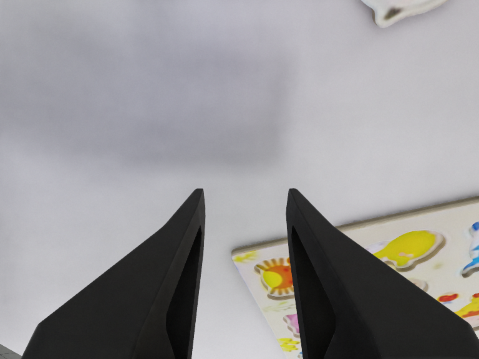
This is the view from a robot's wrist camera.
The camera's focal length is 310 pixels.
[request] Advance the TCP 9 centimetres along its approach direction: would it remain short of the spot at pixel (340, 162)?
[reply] No
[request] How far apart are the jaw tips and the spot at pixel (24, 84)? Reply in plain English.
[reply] approx 12.3 centimetres
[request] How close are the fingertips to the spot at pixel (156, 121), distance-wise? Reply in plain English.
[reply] Close to 7.1 centimetres.
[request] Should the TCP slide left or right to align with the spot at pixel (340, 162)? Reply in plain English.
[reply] For the spot at pixel (340, 162), it's right.
